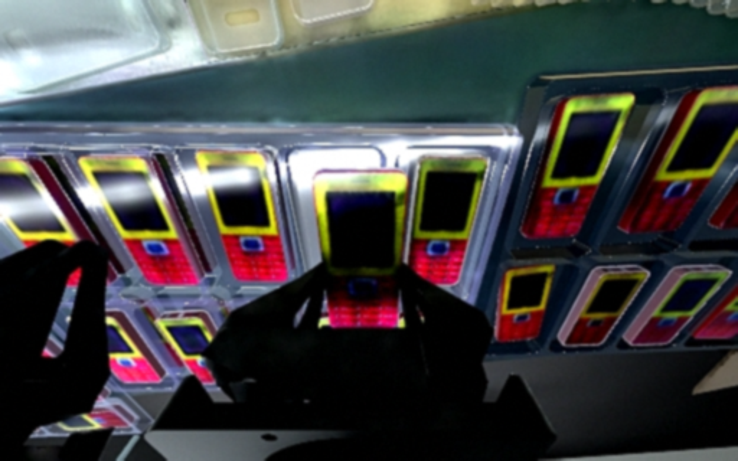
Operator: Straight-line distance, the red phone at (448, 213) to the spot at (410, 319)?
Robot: 3.7 inches
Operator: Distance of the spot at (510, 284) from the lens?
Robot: 9.8 inches
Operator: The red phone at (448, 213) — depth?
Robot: 7.3 inches
